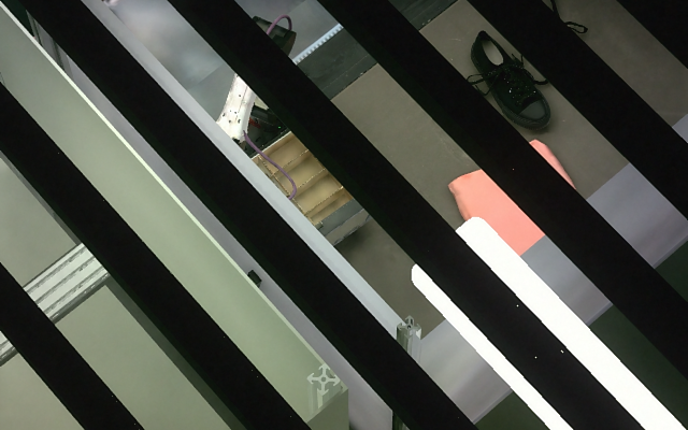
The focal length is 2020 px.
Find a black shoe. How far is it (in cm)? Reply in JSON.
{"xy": [525, 96], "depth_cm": 447.0}
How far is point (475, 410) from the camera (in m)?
4.20
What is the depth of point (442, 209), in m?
4.43
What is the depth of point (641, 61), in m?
4.55
